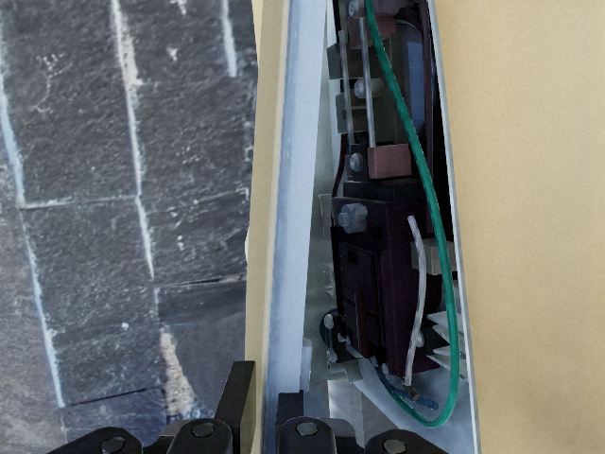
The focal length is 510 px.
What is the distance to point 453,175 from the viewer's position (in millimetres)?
151

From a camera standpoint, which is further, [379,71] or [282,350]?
[379,71]

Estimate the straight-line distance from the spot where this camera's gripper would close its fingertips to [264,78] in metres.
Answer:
0.10

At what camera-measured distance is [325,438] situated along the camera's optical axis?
10.8 cm

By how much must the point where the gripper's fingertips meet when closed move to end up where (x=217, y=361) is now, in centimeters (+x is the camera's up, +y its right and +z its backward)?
(-10.8, -8.9, -44.7)

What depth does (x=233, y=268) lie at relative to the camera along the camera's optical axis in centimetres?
59.2

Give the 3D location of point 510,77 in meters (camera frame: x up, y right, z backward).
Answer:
(0.036, 0.050, -0.124)

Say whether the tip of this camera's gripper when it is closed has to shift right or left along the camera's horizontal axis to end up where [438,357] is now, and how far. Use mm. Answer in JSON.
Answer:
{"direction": "right", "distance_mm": 65}

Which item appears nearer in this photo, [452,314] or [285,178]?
[285,178]

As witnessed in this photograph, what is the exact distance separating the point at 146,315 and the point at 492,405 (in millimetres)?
482

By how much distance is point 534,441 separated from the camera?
0.14m

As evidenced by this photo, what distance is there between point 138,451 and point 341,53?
191 millimetres

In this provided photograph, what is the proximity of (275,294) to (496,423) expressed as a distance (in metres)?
0.07

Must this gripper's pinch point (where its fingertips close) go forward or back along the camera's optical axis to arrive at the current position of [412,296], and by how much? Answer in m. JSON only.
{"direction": "forward", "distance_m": 0.060}

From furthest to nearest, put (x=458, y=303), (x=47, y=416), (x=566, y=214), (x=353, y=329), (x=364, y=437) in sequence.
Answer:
(x=364, y=437)
(x=47, y=416)
(x=353, y=329)
(x=458, y=303)
(x=566, y=214)

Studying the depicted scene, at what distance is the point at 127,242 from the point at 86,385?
164 millimetres

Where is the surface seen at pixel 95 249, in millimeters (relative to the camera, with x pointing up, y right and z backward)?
(-23, -218, -543)

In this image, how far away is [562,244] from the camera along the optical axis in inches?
4.63

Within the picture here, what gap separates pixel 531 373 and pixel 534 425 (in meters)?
0.01

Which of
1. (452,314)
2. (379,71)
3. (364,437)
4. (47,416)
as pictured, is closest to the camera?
(452,314)

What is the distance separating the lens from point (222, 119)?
0.56 metres

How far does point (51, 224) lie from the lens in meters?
0.53

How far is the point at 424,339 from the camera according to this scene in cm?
21.1

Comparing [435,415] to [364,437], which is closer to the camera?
[435,415]

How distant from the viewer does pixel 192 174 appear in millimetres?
561

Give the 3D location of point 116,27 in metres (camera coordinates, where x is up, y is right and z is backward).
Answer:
(0.199, -0.186, -0.515)

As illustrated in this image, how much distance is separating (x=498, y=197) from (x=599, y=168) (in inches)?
1.14
